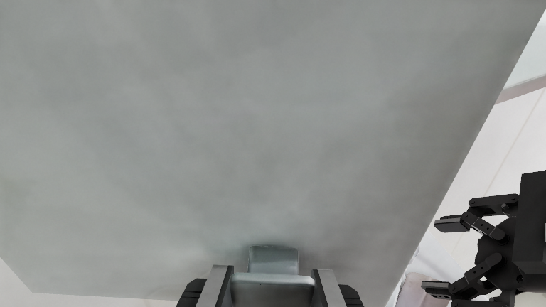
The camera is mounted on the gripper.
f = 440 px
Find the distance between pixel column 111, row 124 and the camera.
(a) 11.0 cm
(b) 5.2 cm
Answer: a
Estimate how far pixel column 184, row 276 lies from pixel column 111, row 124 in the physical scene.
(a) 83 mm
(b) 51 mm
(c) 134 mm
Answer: a
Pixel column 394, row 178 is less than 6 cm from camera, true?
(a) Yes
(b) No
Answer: b
